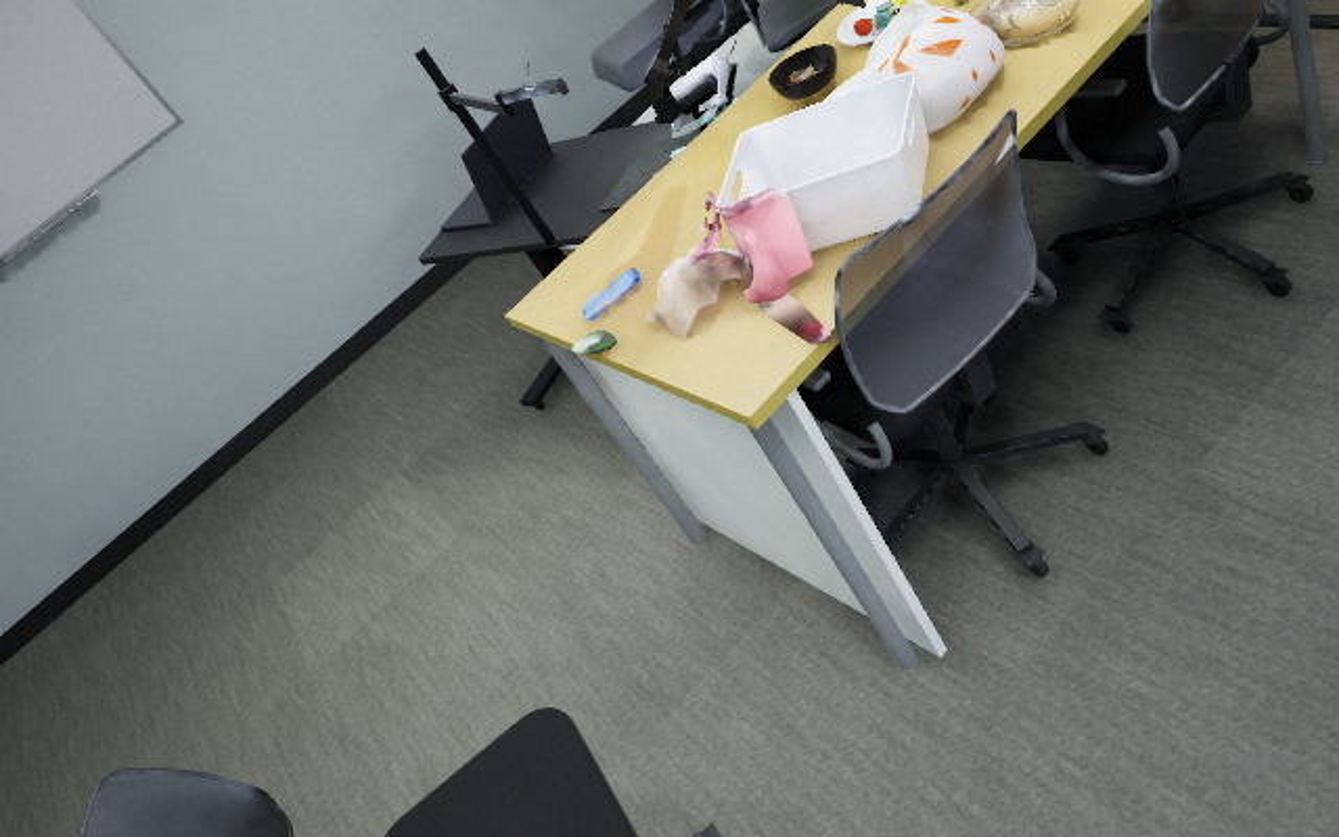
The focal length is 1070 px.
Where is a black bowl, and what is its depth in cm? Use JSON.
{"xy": [825, 74], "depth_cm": 246.6}
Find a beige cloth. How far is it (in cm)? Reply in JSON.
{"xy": [687, 283], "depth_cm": 206.0}
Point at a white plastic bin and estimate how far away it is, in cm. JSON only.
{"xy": [858, 137], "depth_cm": 215.2}
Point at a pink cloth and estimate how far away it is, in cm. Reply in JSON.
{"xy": [758, 224], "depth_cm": 199.7}
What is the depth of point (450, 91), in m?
2.756
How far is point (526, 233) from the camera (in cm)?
317.6
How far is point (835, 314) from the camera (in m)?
1.812
